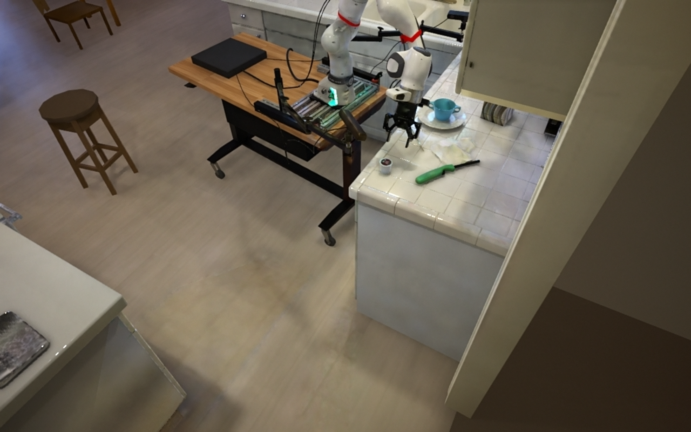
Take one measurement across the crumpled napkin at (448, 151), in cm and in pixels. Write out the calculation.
True span: about 15.7 cm
Opposite edges: (433, 152), (471, 150)
Span in pixels = sqrt((471 - 433)^2 + (152 - 150)^2) = 38 px
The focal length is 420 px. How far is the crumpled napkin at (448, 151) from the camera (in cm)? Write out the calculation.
Depth = focal length * true span / span in pixels = 420 * 15.7 / 38 = 173.5 cm
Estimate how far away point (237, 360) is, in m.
2.107
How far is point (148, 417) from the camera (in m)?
1.690
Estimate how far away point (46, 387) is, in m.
1.208
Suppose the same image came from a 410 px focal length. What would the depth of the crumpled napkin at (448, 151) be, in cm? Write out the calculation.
Depth = focal length * true span / span in pixels = 410 * 15.7 / 38 = 169.4 cm
